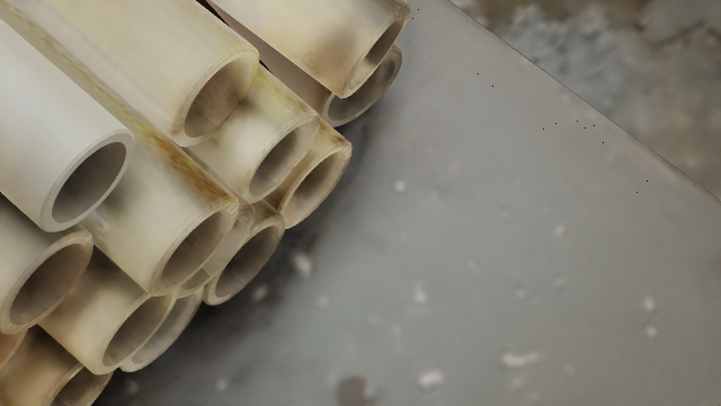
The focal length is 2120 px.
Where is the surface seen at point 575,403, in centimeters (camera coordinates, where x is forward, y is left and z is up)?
(42.6, -4.3, -4.0)

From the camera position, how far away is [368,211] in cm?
44.3

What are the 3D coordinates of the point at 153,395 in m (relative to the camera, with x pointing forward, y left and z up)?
(0.416, 0.041, -0.038)

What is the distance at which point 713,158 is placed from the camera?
4.575 feet

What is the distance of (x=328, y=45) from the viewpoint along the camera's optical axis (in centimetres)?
41.5

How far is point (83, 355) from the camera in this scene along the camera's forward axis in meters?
0.38

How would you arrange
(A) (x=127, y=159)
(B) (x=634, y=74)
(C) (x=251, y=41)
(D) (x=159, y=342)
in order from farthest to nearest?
(B) (x=634, y=74)
(C) (x=251, y=41)
(D) (x=159, y=342)
(A) (x=127, y=159)

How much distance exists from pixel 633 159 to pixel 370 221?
6.1 centimetres

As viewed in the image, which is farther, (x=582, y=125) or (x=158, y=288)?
(x=582, y=125)

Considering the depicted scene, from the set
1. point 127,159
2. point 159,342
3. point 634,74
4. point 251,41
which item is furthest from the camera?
point 634,74

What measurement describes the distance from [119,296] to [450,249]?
0.286 ft

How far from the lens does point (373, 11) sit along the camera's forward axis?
41.4 centimetres

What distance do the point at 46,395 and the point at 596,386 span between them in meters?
0.11

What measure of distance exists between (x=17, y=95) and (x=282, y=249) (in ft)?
0.32

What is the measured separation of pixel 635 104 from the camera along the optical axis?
140.9 centimetres

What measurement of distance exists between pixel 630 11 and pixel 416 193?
102.4cm

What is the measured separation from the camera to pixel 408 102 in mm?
458

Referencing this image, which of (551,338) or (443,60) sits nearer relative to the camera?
(551,338)

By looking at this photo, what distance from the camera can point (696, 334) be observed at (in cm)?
43.7

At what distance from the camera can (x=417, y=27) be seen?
0.47 meters

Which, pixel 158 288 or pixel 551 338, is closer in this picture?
pixel 158 288

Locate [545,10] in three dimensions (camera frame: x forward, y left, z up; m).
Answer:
(1.440, -0.126, 0.131)

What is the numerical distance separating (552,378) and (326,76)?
0.250 ft
